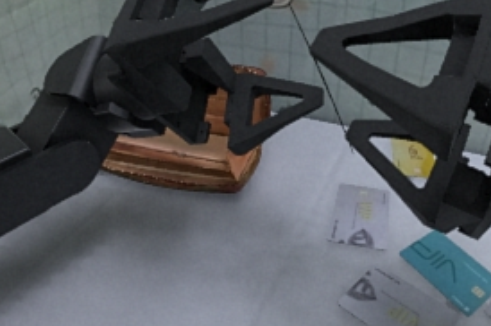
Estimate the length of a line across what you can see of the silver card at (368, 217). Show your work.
Real span ≈ 5.4 cm
Edge pixels: (333, 211), (388, 221)
Span in the image = √((388 − 333)² + (221 − 211)²) = 56 px
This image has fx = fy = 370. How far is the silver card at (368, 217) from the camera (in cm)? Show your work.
Depth = focal length × real span / span in the image = 370 × 5.4 / 56 = 35.7 cm
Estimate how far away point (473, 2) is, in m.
0.11
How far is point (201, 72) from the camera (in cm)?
26.9
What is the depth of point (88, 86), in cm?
24.1
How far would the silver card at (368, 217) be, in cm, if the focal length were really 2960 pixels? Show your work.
Depth = focal length × real span / span in the image = 2960 × 5.4 / 56 = 285.4 cm
